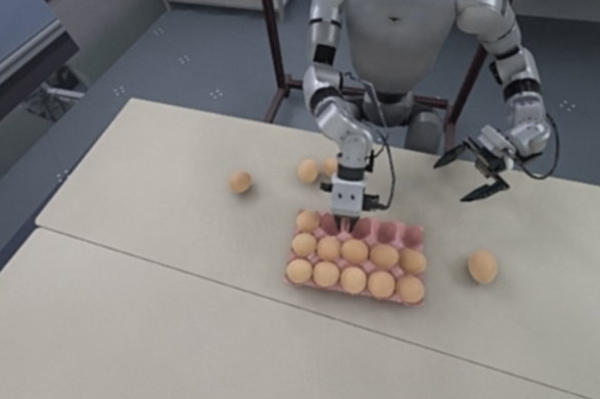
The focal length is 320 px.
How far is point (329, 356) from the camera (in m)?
0.523
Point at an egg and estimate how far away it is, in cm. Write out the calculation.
Position in the image: (488, 266)
Opposite edges: (482, 251), (482, 282)
Span in pixels = 282 - 251 = 31 px
Actual span ≈ 5.2 cm
Distance from the camera = focal length * actual span / span in pixels = 320 * 5.2 / 31 = 53.7 cm
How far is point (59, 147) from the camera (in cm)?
187.9
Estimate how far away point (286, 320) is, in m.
0.558
